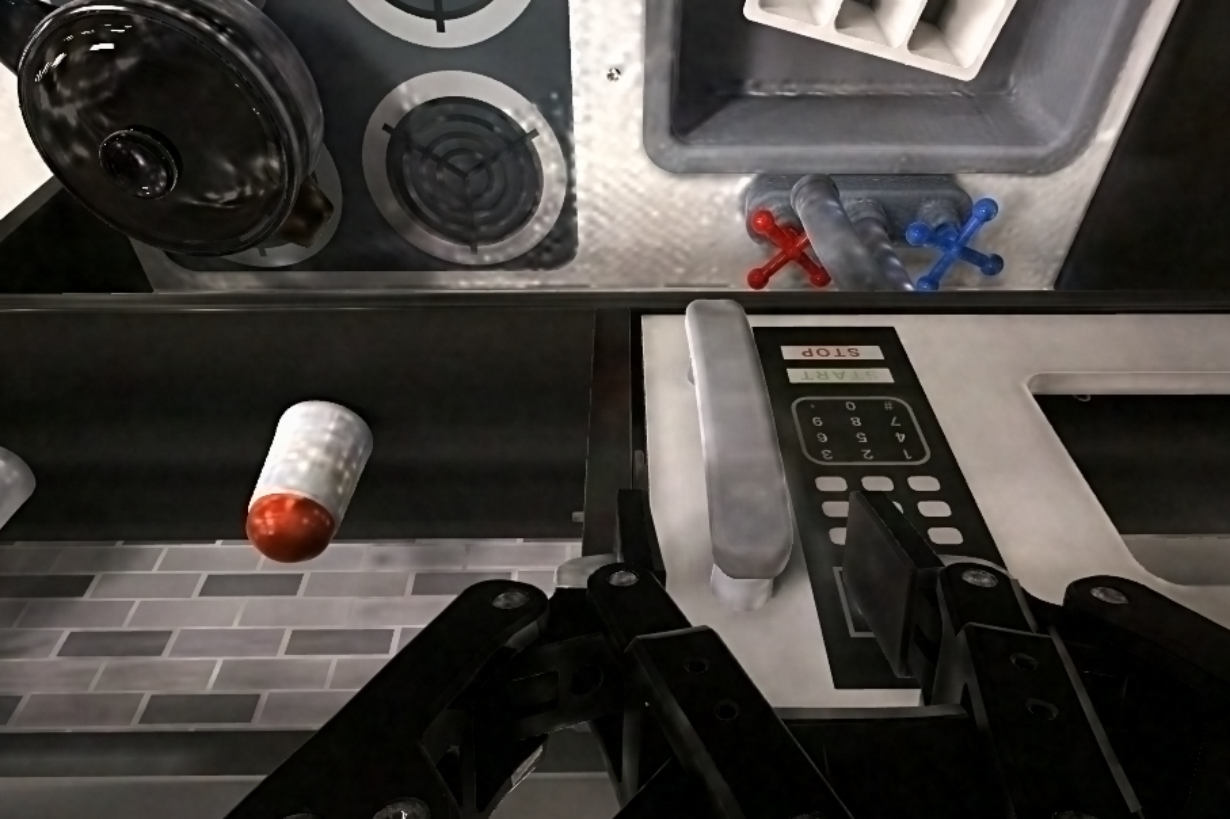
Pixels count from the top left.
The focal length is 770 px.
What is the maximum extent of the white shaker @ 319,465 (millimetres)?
62 mm
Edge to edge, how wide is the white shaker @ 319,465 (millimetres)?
31 mm
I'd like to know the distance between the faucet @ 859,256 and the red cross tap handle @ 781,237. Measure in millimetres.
107 mm
